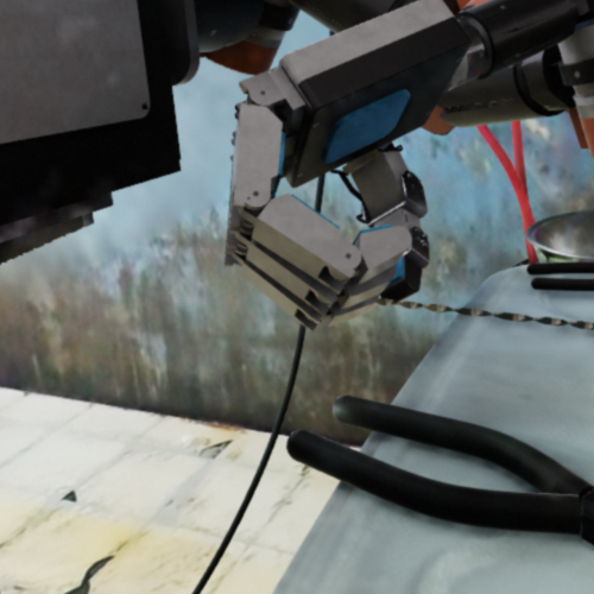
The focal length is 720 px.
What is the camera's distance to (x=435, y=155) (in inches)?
69.17

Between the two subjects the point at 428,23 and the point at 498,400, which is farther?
the point at 428,23

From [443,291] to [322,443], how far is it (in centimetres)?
162.9

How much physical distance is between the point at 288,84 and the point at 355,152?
10.0cm

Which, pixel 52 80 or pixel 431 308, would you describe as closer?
pixel 431 308

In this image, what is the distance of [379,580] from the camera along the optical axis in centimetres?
23.3

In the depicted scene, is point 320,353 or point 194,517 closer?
point 194,517

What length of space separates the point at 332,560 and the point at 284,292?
203 millimetres

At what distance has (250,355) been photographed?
7.329ft

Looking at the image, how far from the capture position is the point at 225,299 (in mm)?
2205

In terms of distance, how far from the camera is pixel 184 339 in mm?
2329

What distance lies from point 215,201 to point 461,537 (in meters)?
1.909

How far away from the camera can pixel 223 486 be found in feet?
6.746

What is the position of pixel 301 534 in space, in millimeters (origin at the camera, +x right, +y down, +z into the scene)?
(13, 583, 1831)

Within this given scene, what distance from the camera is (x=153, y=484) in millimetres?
2102

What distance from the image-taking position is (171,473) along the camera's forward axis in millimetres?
2144

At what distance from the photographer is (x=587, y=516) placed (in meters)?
0.233

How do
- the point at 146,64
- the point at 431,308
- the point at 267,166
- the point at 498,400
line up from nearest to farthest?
the point at 498,400
the point at 267,166
the point at 431,308
the point at 146,64

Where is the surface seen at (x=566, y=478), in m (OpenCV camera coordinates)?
(0.094, 0.063, 0.251)

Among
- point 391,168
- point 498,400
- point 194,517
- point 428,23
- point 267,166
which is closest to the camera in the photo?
point 498,400

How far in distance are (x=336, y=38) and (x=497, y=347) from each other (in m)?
0.193

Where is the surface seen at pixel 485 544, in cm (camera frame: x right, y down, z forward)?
(6.3, 8.3, 24.4)

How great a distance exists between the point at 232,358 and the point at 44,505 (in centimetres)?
64.2
